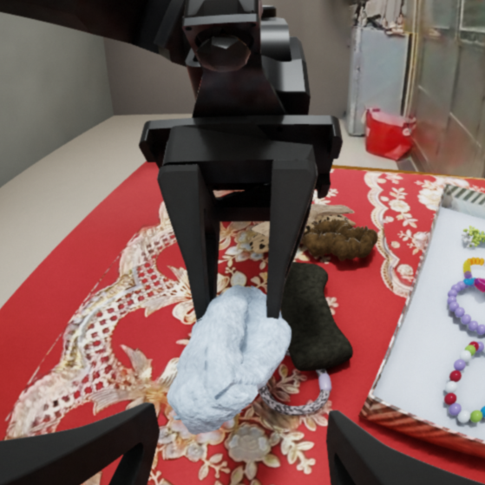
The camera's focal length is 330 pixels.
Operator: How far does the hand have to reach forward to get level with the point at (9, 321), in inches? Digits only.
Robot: 6.2
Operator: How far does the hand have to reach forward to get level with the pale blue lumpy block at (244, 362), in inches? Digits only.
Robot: 0.5
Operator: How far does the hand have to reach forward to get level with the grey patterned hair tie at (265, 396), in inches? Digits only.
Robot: 4.6
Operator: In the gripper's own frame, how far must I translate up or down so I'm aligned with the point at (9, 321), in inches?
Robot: down 2.4
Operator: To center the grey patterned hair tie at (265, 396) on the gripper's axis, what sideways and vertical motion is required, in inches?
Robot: right 0.2 and down 2.9
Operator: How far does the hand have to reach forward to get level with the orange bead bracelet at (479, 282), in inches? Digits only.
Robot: 7.3
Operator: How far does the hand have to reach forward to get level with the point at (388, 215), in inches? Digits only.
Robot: 13.2
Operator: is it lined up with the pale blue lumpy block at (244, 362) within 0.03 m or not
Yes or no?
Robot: yes
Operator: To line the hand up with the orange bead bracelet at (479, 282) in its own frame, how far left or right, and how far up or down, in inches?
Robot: right 8.3 and down 0.7
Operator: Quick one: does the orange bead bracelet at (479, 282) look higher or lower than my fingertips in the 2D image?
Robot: higher
